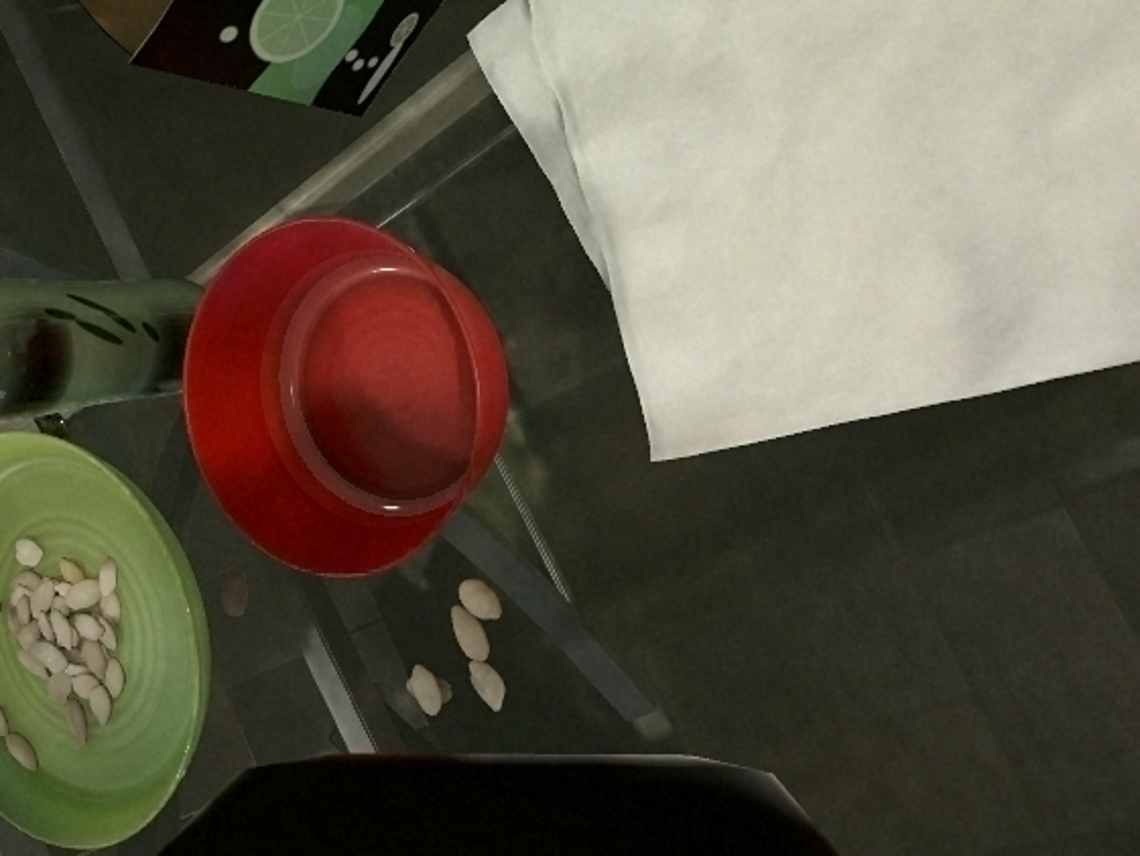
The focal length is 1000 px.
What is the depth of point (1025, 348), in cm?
27.6
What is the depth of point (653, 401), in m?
0.32
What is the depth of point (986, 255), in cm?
28.0
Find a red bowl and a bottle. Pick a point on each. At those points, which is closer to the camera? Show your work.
Red bowl: pixel (309, 438), depth ≈ 38.8 cm
Bottle: pixel (86, 338), depth ≈ 34.1 cm
Comparison: 34.1 < 38.8
Closer: bottle
